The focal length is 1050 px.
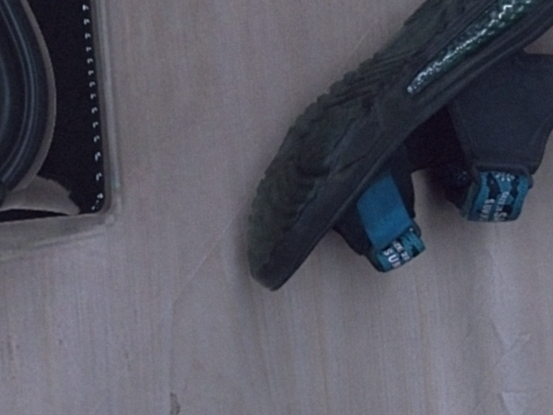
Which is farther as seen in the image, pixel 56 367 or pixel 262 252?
pixel 56 367

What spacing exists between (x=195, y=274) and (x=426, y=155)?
11.8 cm

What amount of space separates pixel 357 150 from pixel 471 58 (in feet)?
0.199

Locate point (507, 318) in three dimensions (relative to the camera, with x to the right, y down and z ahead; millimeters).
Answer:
(102, 49, 456)

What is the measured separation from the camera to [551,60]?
0.408 metres

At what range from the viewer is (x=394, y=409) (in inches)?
18.20

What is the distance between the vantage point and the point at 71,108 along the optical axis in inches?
18.83

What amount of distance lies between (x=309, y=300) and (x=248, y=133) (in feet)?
0.266

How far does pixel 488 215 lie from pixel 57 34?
0.703 feet

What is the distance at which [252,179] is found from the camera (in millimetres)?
477

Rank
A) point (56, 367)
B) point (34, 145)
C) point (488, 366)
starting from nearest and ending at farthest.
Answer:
point (34, 145) → point (488, 366) → point (56, 367)

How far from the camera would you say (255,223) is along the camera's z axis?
0.436 metres

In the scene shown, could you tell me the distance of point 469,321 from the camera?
459 millimetres

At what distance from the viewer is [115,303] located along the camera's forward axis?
48.5 centimetres

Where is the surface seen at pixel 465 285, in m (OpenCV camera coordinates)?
(0.084, 0.034, 0.460)

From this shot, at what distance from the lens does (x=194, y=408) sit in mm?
477

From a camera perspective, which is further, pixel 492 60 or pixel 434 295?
pixel 434 295
